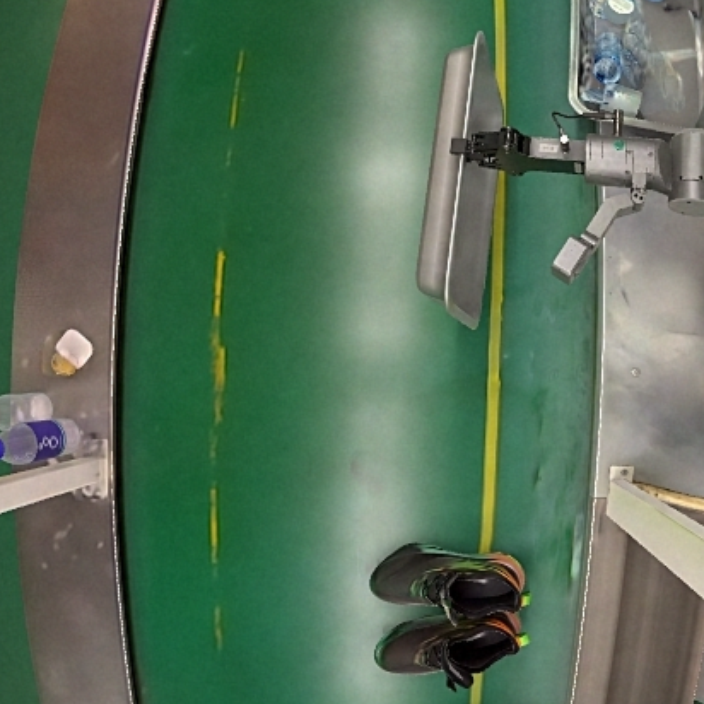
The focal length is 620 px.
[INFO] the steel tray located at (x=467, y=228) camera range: 897 mm
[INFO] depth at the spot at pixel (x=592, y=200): 937 mm
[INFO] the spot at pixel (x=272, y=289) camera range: 1013 mm
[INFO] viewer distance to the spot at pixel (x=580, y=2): 912 mm
